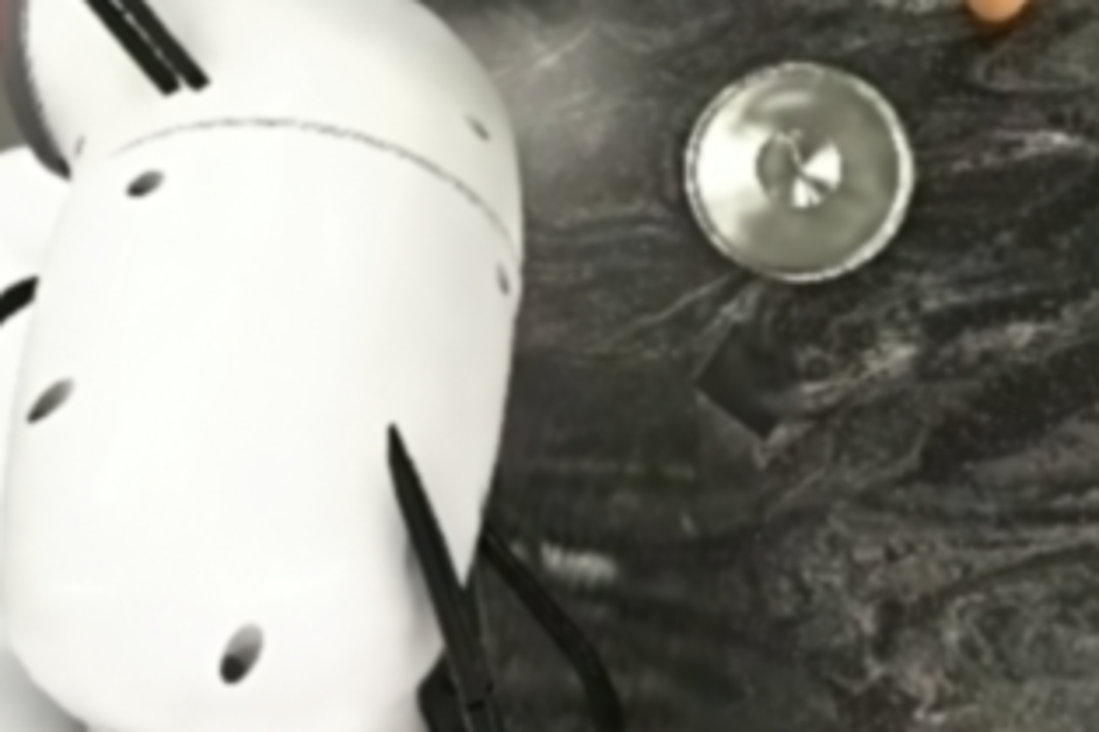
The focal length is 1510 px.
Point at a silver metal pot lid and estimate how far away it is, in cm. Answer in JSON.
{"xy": [834, 180], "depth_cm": 81.3}
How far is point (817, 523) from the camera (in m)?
0.774
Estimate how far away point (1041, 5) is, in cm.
83.4
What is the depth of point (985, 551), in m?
0.760
